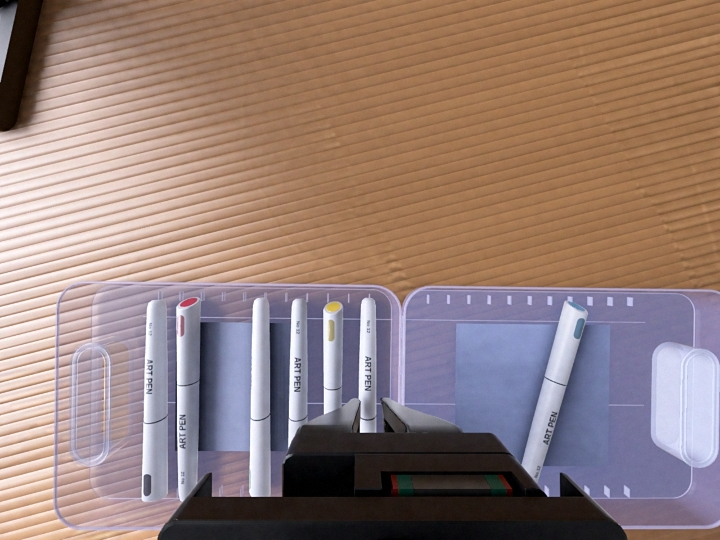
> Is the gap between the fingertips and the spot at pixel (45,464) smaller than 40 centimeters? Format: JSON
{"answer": true}
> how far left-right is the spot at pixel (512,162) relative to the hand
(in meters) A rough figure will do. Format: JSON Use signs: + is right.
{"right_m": 0.10}
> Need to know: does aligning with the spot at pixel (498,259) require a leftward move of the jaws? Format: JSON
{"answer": false}
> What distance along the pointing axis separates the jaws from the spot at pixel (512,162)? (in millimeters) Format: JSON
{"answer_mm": 16}
